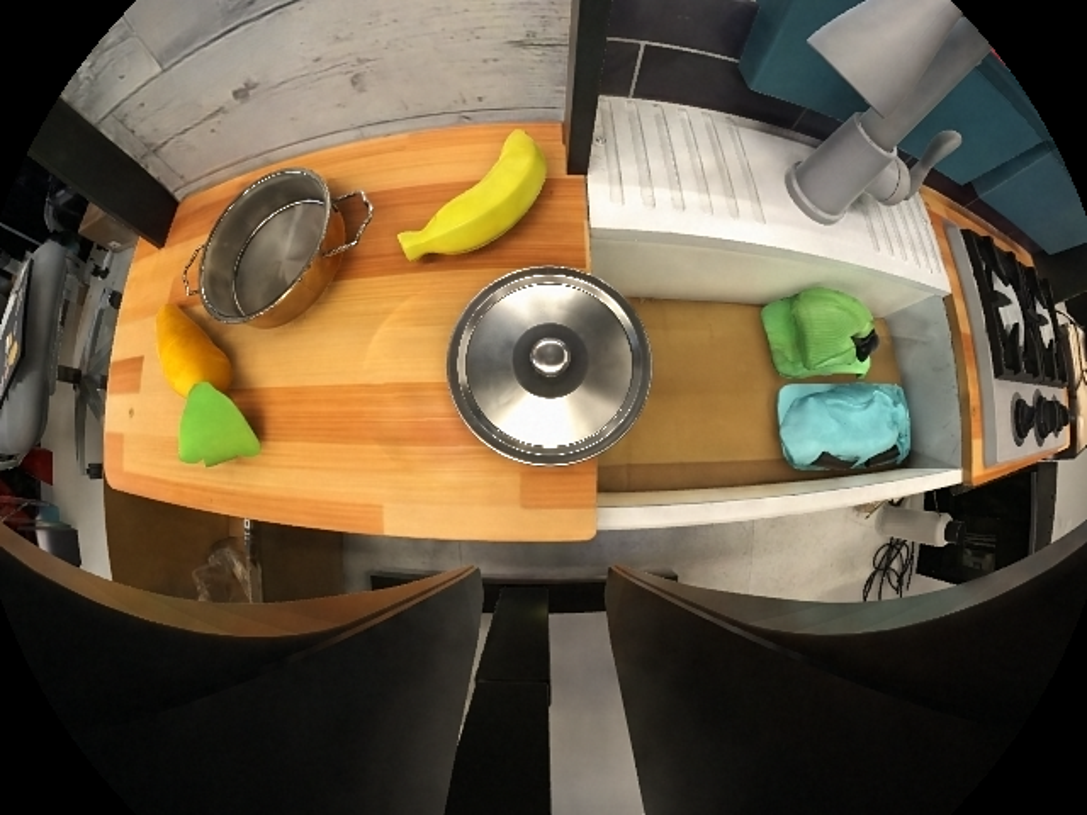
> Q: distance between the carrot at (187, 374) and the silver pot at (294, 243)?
Roughly 0.101 metres.
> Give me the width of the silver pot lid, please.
Somewhere near 0.098 metres.
